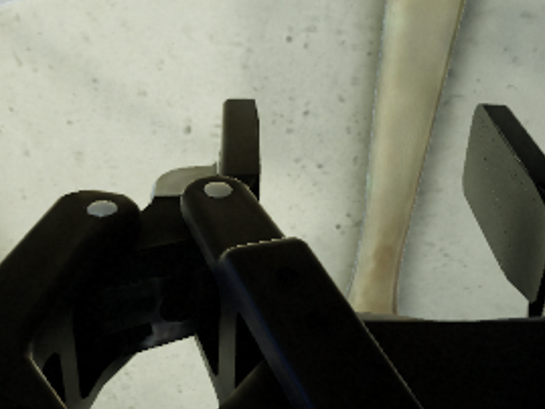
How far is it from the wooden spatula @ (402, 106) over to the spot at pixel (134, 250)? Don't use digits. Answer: seventeen centimetres
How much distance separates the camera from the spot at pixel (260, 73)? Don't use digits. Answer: twenty-seven centimetres
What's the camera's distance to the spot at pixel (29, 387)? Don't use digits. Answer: nine centimetres
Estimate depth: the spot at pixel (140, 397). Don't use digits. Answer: thirty-five centimetres
